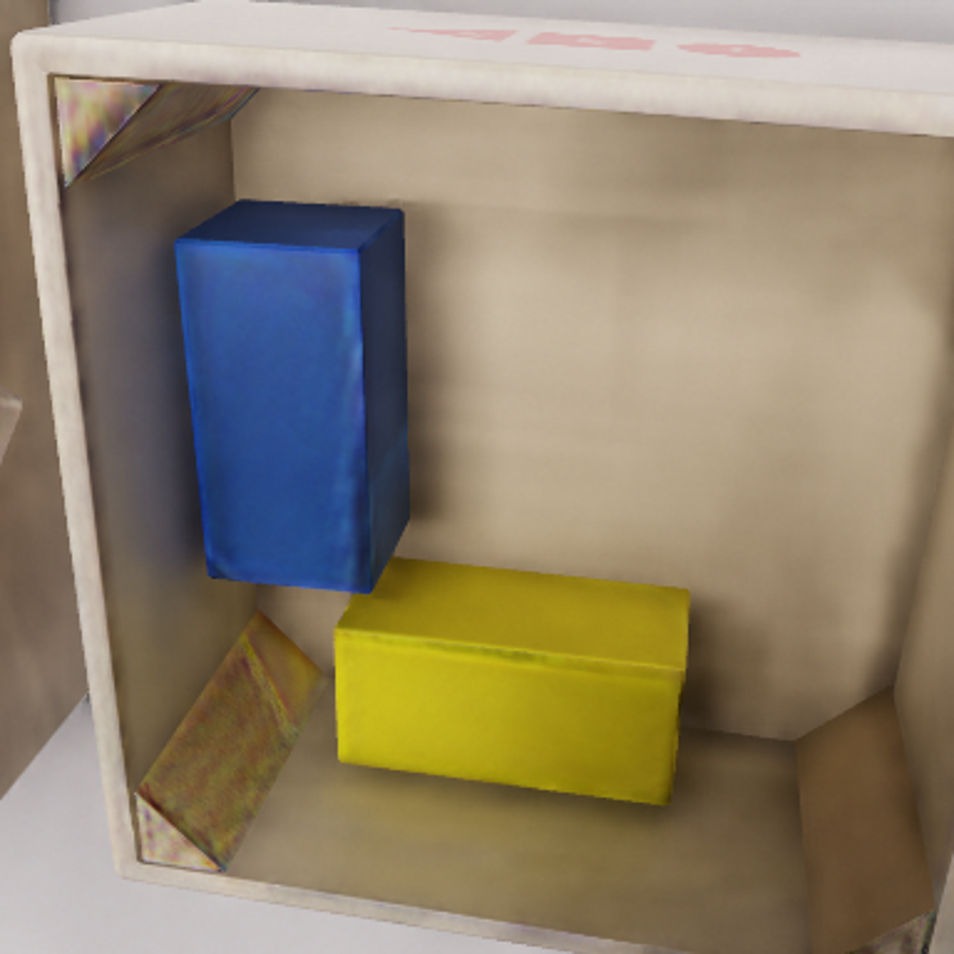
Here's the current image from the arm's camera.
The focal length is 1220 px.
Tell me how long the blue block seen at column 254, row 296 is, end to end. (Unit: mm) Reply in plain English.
Measured end to end, the blue block seen at column 254, row 296 is approximately 63 mm.
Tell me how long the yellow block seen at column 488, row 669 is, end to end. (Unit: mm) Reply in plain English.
Measured end to end, the yellow block seen at column 488, row 669 is approximately 59 mm.
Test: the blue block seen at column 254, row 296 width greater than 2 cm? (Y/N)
Y
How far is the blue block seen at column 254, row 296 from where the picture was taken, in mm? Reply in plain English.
The blue block seen at column 254, row 296 is at a depth of 182 mm.
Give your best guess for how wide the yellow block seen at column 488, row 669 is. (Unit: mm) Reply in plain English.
To grasp the yellow block seen at column 488, row 669, the gripper must open about 38 mm.
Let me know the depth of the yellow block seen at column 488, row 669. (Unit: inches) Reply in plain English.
In camera coordinates, the yellow block seen at column 488, row 669 has a depth of 8 in.
